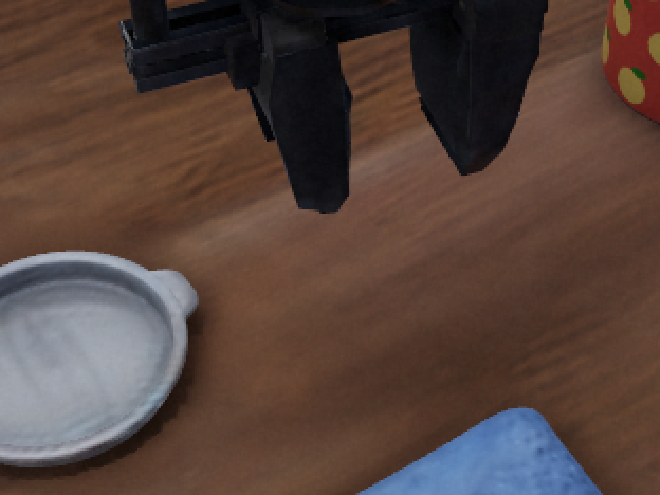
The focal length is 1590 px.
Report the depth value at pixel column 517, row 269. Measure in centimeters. Pixel column 517, row 269 sits about 42.4 cm away.
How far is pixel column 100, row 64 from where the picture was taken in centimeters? 48.6 cm or so.
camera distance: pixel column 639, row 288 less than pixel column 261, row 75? no
